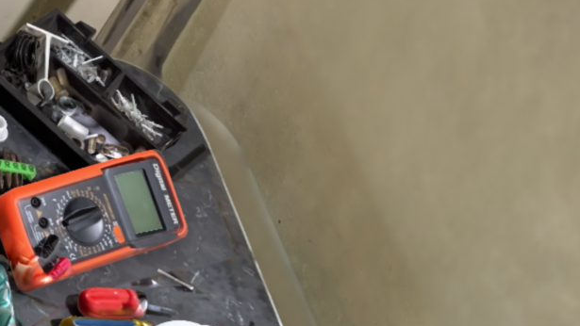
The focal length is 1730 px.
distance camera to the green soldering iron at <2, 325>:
1.50 meters
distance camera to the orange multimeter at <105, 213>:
1.61 meters
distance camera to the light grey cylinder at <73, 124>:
1.71 meters
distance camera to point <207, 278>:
1.70 meters
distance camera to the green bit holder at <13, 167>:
1.64 meters
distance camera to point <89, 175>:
1.61 meters
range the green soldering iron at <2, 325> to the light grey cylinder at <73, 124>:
0.28 meters
